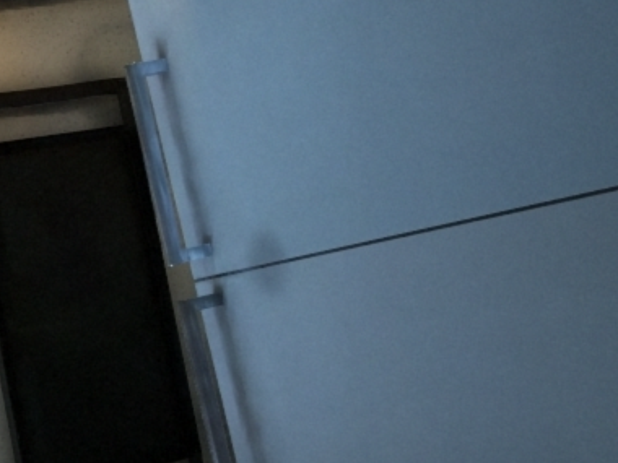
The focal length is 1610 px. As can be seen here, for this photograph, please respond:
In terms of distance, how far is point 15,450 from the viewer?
179.8 centimetres

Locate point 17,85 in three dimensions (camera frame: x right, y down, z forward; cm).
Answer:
(-34.3, -17.2, 186.7)

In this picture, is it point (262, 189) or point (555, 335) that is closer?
point (555, 335)

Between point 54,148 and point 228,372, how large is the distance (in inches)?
23.06

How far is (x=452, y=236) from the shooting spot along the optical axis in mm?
1066

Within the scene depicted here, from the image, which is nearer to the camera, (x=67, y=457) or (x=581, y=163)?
(x=581, y=163)

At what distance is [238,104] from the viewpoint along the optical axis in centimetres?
126.6

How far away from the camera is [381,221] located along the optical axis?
1132 mm

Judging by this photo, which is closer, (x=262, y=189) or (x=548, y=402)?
(x=548, y=402)

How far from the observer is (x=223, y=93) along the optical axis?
1282 mm

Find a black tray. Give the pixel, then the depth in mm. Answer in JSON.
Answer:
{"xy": [67, 236], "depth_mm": 1857}

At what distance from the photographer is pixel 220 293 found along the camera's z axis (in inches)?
53.13

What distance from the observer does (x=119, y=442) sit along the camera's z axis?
1858mm

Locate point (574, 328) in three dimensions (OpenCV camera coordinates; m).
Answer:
(0.157, 0.057, 0.984)

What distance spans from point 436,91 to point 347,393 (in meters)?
0.274

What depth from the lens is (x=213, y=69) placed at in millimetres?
1287

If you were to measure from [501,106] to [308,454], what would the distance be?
398mm

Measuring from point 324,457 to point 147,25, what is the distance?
39.6cm
